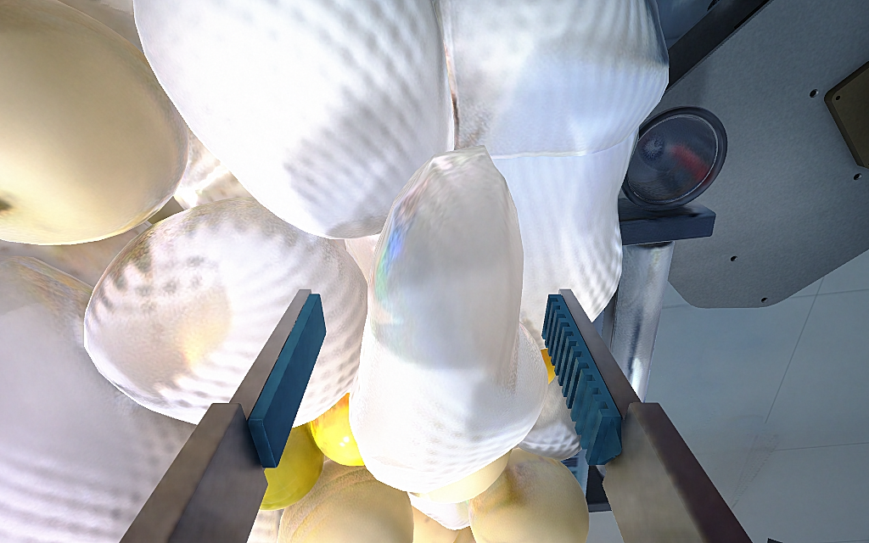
Query: The dark grey disc at pixel (665, 135) within 20 centimeters of the fingers' ends? (Y/N)
Result: N.
Query: sideways + vertical offset from gripper axis to the surface at (34, 280)
Result: 13.9 centimeters left / 0.3 centimeters up.
Query: Determine if the end effector, advanced 6 centimeters along its pointing direction, would still be short of the surface at (108, 68). (Y/N)
Result: N.
Query: To aim straight at the surface at (108, 68), how far up or down in the gripper frame should the gripper travel?
Result: 6.8 centimeters up.
Query: Is the surface at (108, 68) rightward of where the gripper currently is? (Y/N)
Result: N.
Query: How far are the fingers' ends from the surface at (618, 114)?
Result: 9.2 centimeters.
Query: Please tell me the depth of the surface at (34, 280) as seen from the camera.
Result: 14.1 centimeters.
